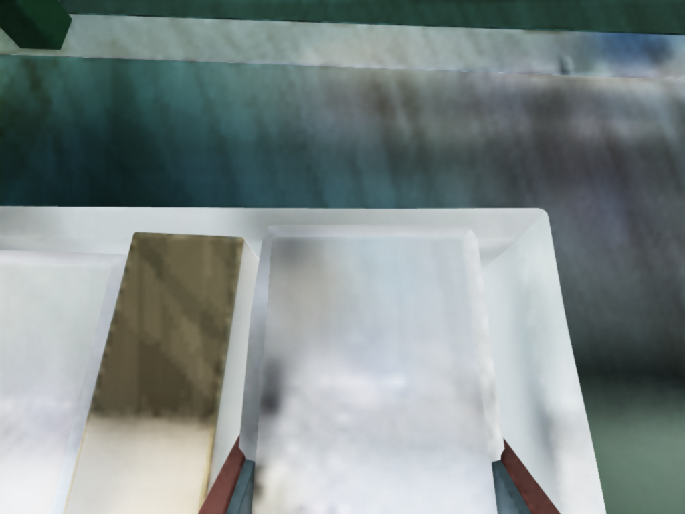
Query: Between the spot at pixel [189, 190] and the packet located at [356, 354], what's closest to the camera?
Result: packet located at [356, 354]
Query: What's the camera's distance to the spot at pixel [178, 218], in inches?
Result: 6.0
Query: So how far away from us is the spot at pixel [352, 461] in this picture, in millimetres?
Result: 103
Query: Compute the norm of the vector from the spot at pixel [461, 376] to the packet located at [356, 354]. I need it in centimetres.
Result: 3.3
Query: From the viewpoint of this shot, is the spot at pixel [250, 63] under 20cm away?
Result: No.
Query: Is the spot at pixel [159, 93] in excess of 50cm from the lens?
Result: No.
